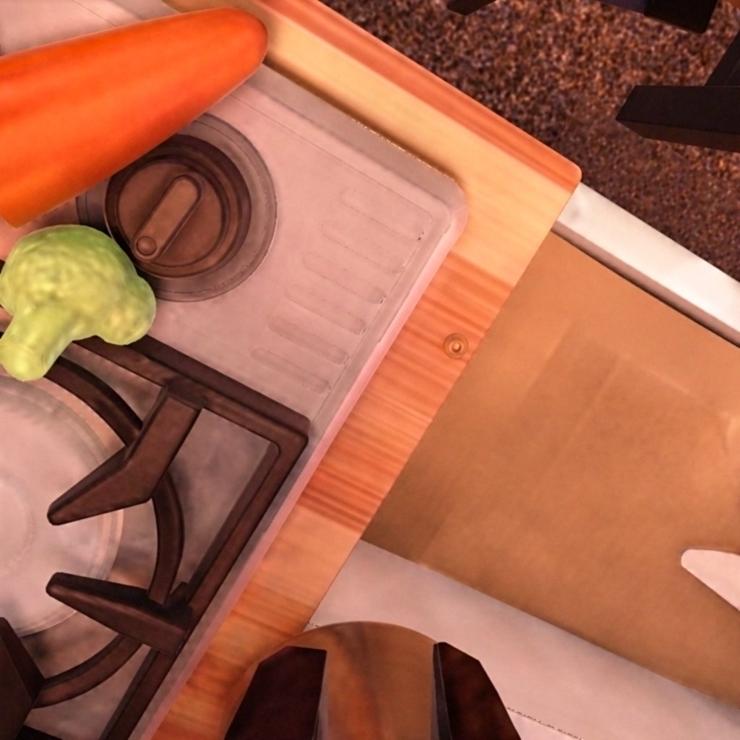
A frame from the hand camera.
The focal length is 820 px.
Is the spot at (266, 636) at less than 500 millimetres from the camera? Yes.
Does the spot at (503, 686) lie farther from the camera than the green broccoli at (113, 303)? Yes.
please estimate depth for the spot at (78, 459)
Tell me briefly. I'd estimate 218 millimetres.
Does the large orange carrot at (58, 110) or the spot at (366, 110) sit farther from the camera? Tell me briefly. The spot at (366, 110), I'd say.
